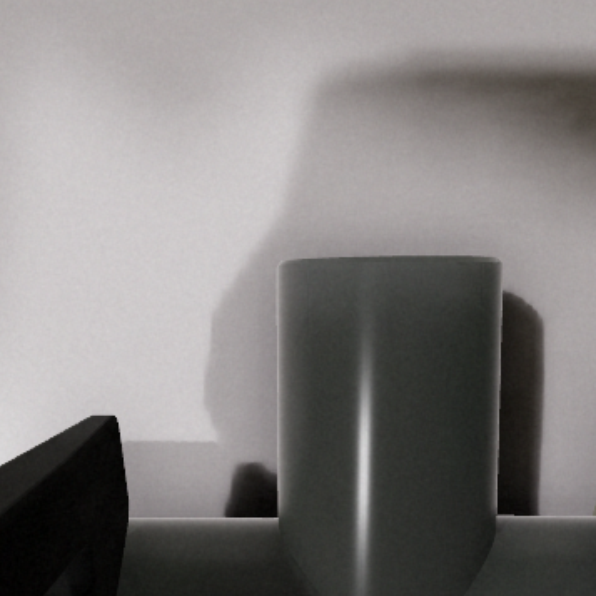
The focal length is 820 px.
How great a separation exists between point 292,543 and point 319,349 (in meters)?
0.024

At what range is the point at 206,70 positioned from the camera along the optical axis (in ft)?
0.355

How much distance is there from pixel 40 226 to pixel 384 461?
0.188 feet

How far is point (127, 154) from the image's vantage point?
110 mm

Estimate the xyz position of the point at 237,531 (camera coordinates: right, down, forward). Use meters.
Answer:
(-0.007, 0.028, 0.099)

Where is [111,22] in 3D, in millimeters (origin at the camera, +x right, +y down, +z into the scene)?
(-25, -36, 108)

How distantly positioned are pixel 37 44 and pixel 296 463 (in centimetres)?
6.4

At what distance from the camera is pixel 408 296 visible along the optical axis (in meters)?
0.085

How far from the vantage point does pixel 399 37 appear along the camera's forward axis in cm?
10.7

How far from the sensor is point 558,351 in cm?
11.2

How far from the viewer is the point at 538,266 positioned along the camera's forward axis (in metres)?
0.111

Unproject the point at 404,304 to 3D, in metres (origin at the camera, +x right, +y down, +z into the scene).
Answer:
(0.011, 0.001, 0.085)

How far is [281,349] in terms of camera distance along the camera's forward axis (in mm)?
95

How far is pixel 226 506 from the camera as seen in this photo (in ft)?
0.381

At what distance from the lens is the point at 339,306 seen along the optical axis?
0.285 ft

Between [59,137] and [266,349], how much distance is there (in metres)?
0.040

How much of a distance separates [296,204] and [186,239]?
16 millimetres
